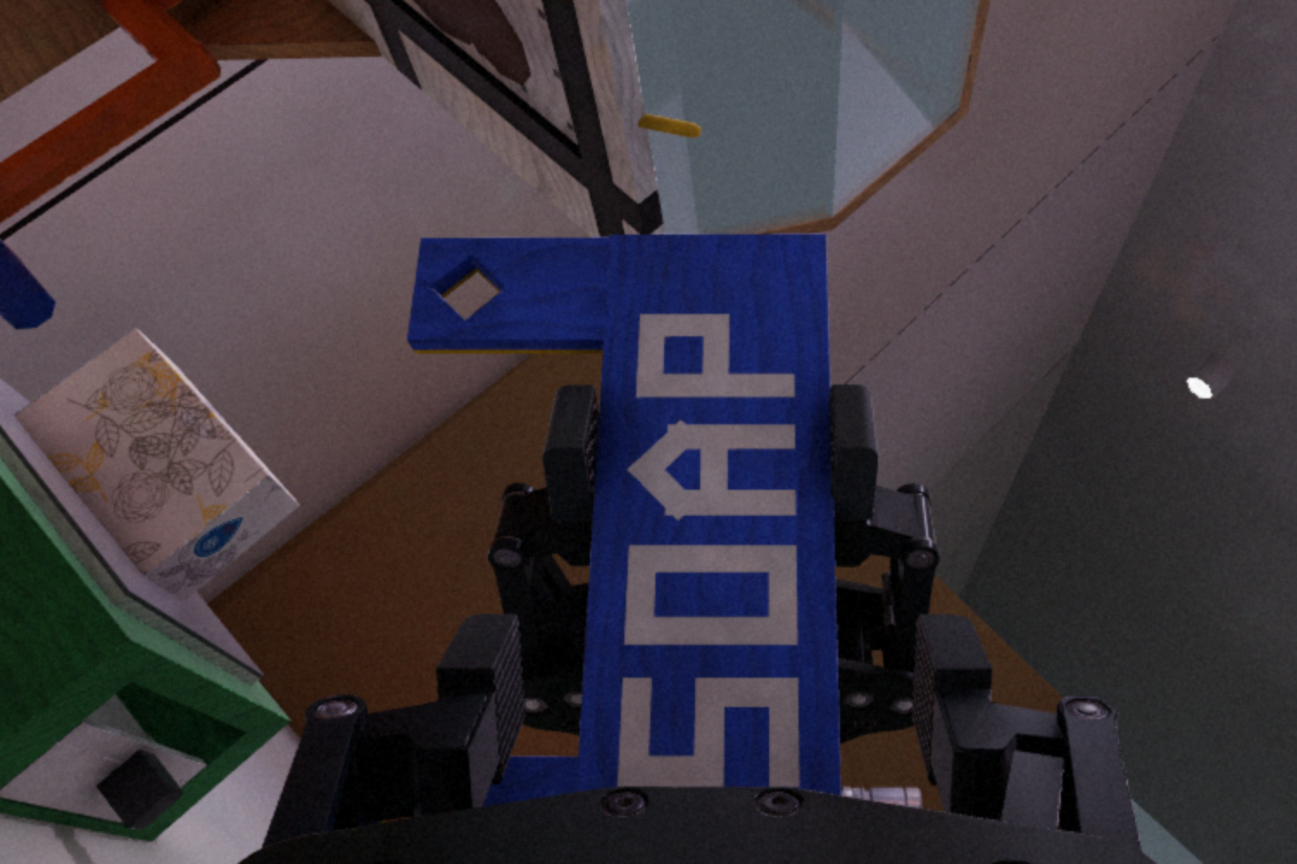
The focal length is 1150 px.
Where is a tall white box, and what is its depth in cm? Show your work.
Location: (112, 454)
Opposite edges: (79, 369), (236, 557)
Apparent span = √((236 - 79)² + (557 - 369)²) = 245 px
True span ≈ 10.5 cm
Depth = focal length × true span / apparent span = 1150 × 10.5 / 245 = 49.3 cm
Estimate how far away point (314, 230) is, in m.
0.811
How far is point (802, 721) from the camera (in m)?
0.195
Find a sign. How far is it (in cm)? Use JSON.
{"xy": [670, 694], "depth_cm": 19.7}
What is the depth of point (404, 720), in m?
0.149
